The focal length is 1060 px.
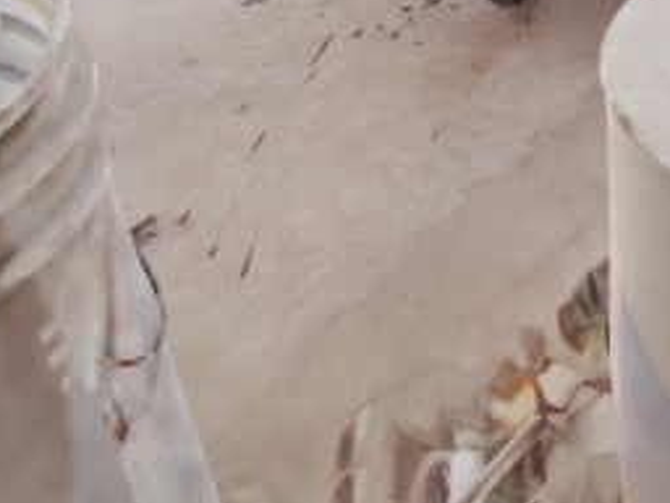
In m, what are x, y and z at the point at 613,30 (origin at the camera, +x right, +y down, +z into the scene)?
(0.128, -0.102, 0.488)

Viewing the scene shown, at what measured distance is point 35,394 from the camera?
51.7 centimetres

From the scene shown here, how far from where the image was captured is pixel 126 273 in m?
0.589

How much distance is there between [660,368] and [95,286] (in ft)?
0.922

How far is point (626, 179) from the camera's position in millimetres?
450

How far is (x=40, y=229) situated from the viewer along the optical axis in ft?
1.662

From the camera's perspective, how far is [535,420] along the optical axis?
2.417 ft

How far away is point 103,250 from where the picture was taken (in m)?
0.561

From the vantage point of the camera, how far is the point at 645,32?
1.581 feet

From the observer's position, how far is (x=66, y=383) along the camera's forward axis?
0.532 metres

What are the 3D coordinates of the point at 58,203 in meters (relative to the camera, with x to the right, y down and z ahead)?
(-0.127, -0.021, 0.522)

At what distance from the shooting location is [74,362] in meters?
0.536

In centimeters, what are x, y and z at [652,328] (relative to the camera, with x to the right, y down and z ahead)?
(14.6, 3.5, 47.5)
